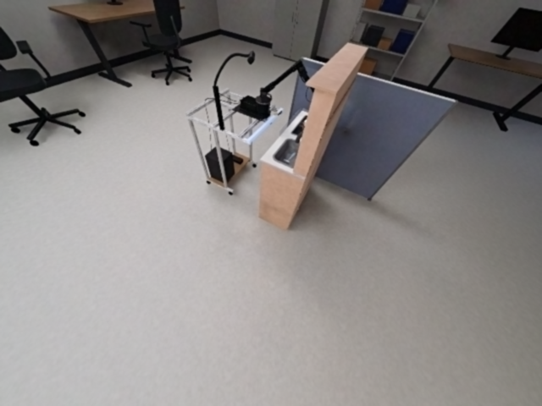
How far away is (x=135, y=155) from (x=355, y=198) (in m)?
2.35

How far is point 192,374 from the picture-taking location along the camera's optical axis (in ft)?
3.15

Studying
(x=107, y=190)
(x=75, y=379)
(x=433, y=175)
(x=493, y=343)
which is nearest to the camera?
(x=75, y=379)

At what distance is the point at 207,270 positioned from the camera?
1.27 m

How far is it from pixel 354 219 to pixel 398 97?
0.98 meters

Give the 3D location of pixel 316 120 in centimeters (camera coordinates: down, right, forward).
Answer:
(-33.0, 18.1, 69.3)

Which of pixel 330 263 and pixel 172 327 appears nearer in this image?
pixel 172 327

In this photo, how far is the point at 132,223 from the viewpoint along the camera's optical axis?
1421 mm

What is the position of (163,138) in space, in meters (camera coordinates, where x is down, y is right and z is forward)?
(-0.763, -1.262, 2.044)

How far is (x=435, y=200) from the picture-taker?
185.5 centimetres

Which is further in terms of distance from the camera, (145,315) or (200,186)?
(200,186)

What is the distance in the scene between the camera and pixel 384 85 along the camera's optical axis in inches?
45.13

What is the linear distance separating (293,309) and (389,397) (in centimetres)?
66.4

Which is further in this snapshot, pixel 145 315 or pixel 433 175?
pixel 433 175

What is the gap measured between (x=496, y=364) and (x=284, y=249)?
1.51m

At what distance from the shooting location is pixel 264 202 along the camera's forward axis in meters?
1.32

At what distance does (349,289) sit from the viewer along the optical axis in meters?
1.28

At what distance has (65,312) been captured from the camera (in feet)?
3.49

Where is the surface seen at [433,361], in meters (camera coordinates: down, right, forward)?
(0.992, 1.013, 1.084)

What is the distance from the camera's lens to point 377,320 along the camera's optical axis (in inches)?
46.53

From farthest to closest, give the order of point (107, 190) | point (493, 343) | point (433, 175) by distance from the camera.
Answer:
point (433, 175)
point (107, 190)
point (493, 343)

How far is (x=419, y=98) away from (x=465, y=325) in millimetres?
1582

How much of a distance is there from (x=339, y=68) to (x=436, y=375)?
5.834 feet
